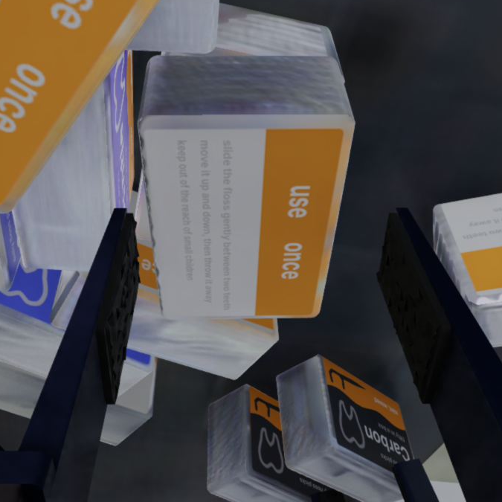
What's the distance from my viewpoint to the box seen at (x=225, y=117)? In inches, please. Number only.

6

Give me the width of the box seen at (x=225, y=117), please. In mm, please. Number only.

56

